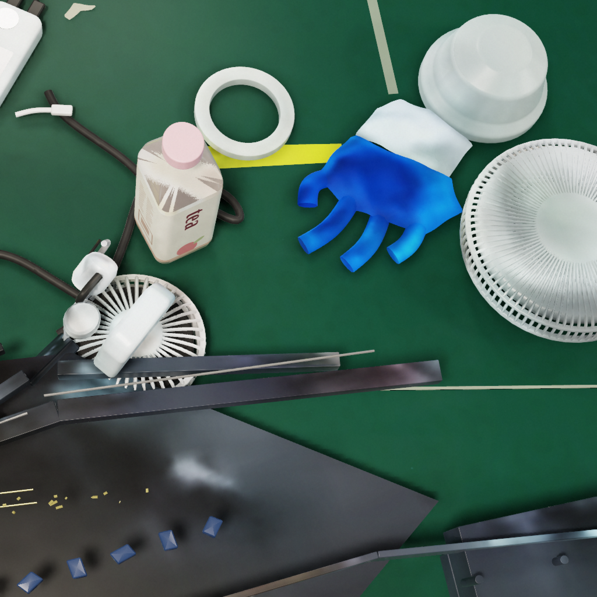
Say the depth of the white tape roll @ x=255, y=151. Give it in millimetres. 1155 mm
distance the white fan @ x=161, y=332 and the blue glove @ x=392, y=196
Give it in millimetres. 302 mm
Find the depth of pixel x=34, y=236. Give it in millimetres. 1095 mm
Is pixel x=456, y=405 out past 800 mm from the camera? Yes or no? yes
Camera distance of the blue glove @ x=392, y=196 in millimetres? 1157 mm
Give the depth of the white fan @ x=161, y=332 relative to the camera. Give it in millimetres. 1032 mm
Give me the range from the camera to pixel x=14, y=284. Give it in millimetres. 1075 mm
